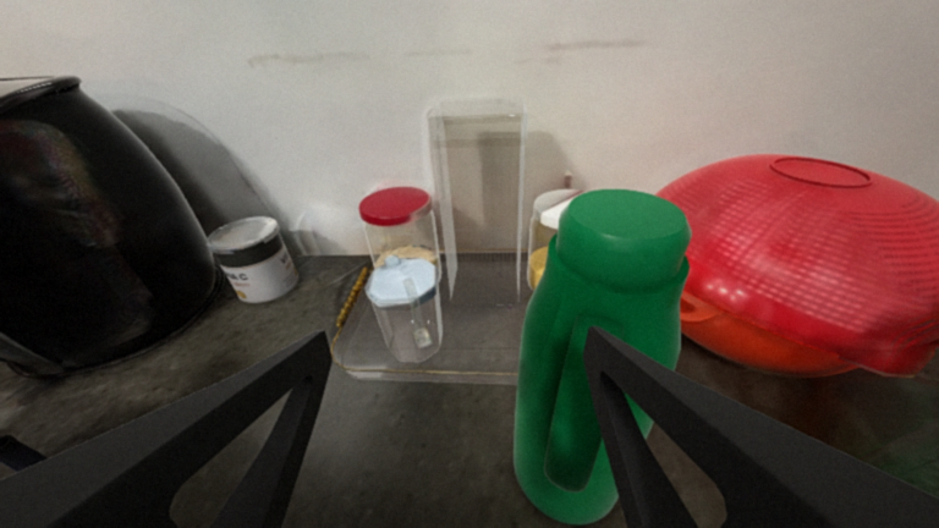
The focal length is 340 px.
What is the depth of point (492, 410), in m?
0.365
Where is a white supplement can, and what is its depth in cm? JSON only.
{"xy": [251, 271], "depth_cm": 49.7}
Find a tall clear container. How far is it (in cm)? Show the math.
Location: (481, 221)
Edge pixels: (442, 225), (522, 225)
Apparent size = 522 - 442 = 80 px
Physical size ~ 9.8 cm
Depth = focal length * physical size / apparent size = 340 * 9.8 / 80 = 41.7 cm
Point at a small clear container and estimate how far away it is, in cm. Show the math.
Location: (412, 341)
Edge pixels: (379, 322), (441, 317)
Apparent size = sqrt((441 - 379)**2 + (322 - 317)**2) = 62 px
Physical size ~ 7.3 cm
Depth = focal length * physical size / apparent size = 340 * 7.3 / 62 = 40.0 cm
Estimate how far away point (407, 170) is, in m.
0.539
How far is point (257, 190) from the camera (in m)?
0.573
